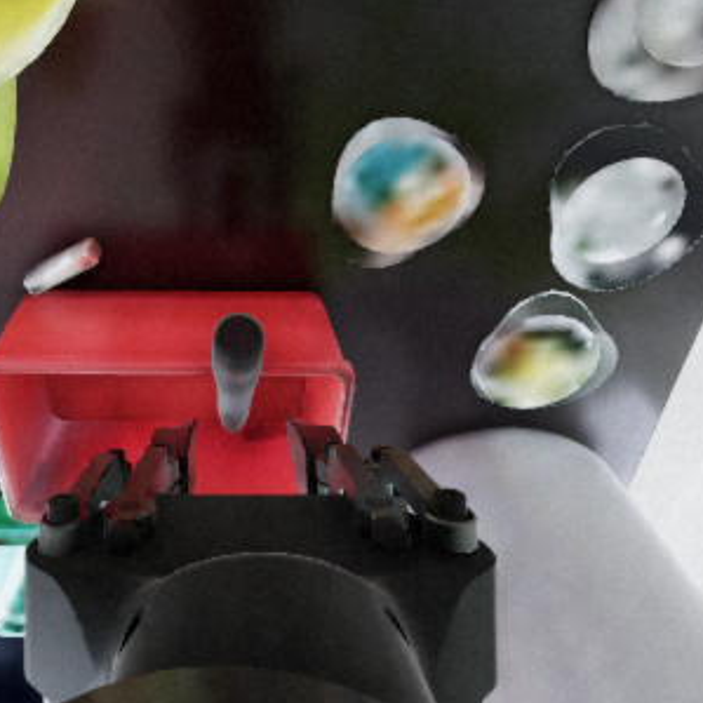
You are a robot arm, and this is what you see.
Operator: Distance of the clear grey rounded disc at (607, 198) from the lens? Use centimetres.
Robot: Around 26.4 centimetres.
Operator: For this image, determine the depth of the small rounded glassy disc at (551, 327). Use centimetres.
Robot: About 30.5 centimetres from the camera.
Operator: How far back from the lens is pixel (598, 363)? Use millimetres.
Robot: Around 332 millimetres.
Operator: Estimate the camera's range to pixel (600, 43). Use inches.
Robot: Approximately 8.7 inches.
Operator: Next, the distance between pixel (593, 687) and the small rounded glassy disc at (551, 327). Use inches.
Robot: Somewhere around 5.3 inches.
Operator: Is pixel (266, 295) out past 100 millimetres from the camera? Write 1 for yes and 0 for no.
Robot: 1
